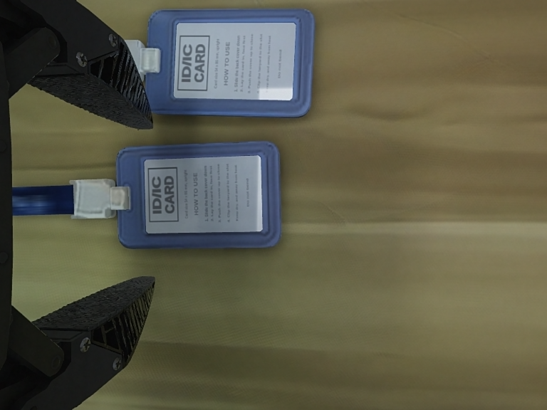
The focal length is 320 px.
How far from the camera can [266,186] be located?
20.7 cm

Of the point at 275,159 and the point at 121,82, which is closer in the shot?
the point at 121,82

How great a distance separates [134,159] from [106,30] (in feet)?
0.327

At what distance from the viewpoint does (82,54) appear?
0.112m

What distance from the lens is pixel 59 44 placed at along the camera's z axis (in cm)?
10.3

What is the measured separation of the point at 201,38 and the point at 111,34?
92 millimetres

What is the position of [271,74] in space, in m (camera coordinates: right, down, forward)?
(-0.001, -0.084, 0.207)

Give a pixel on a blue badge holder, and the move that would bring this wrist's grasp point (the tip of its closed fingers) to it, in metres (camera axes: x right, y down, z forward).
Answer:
(193,197), offset (0.019, -0.004, 0.013)

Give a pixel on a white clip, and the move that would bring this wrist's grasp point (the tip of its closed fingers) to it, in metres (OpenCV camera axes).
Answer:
[86, 196], offset (-0.054, -0.004, 0.017)

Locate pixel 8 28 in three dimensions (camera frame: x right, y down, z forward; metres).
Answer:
(-0.078, -0.052, 0.095)

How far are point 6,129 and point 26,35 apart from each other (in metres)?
0.042

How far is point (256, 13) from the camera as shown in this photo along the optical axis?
20.7 cm

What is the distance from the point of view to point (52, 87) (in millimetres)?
126

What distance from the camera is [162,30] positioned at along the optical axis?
213mm

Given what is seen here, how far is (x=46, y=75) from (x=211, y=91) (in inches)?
4.20

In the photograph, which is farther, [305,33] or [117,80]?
[305,33]

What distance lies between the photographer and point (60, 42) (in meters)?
0.106

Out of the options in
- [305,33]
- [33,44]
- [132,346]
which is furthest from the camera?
[305,33]

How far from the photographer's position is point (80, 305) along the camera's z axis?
14.0 centimetres
